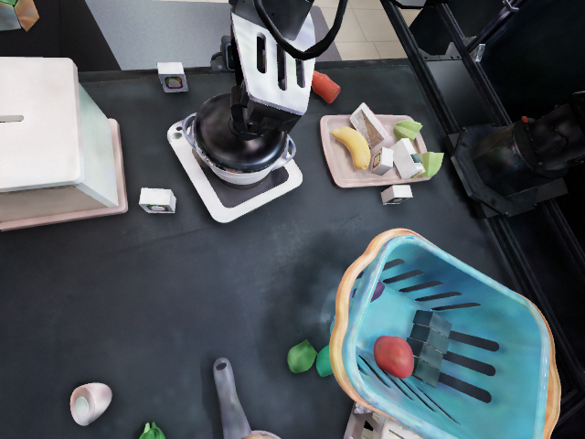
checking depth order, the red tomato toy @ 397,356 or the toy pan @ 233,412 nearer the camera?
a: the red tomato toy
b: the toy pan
b: the toy pan
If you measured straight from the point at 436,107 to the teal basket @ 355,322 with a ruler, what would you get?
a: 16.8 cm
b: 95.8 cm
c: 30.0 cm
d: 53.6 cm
d: 53.6 cm
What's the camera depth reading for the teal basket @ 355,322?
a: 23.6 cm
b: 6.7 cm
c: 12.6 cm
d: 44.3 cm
a: 23.6 cm
